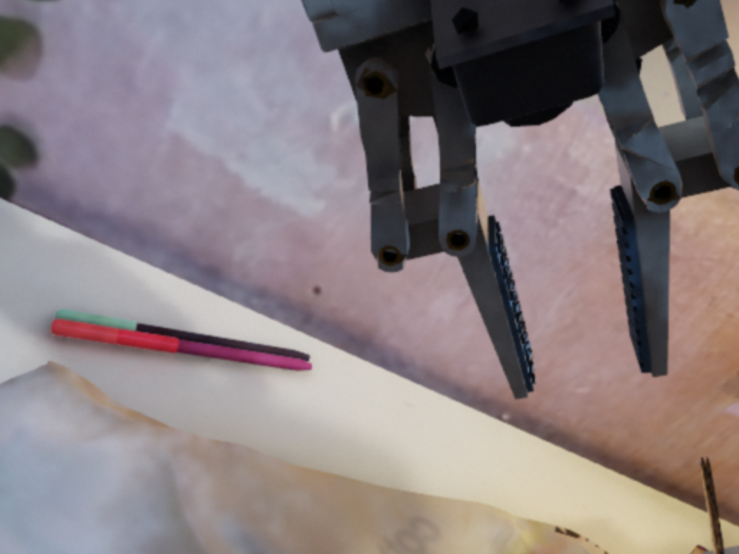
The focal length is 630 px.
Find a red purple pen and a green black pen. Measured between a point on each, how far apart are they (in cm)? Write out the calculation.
Red purple pen: at (174, 346), depth ≈ 40.7 cm
Green black pen: at (181, 334), depth ≈ 41.7 cm
Difference in the image plane ≈ 0.7 cm
Depth difference = 41.7 - 40.7 = 1.0 cm
Straight-line distance = √(difference in the image plane² + depth difference²) = √(0.7² + 1.0²) = 1.2 cm
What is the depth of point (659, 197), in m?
0.150
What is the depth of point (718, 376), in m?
0.482
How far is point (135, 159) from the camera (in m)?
0.427
